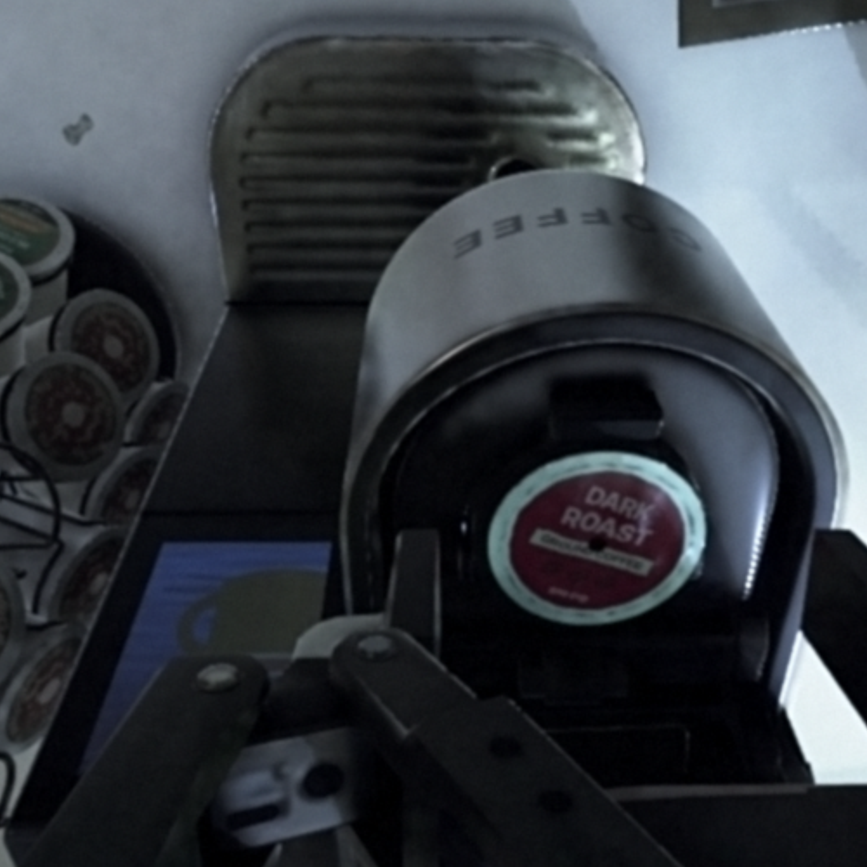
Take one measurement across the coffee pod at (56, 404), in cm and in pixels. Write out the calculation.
Real span ≈ 4.9 cm
Opposite edges: (21, 374), (115, 456)
Span in pixels = √((115 - 21)² + (456 - 374)²) = 125 px
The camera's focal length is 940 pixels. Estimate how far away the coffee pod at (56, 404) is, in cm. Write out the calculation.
Distance = focal length · real span / span in pixels = 940 · 4.9 / 125 = 36.8 cm
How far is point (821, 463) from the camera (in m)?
0.215
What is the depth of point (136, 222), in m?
0.473
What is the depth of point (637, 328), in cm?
19.3
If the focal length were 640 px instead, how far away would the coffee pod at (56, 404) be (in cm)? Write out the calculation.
Distance = focal length · real span / span in pixels = 640 · 4.9 / 125 = 25.1 cm
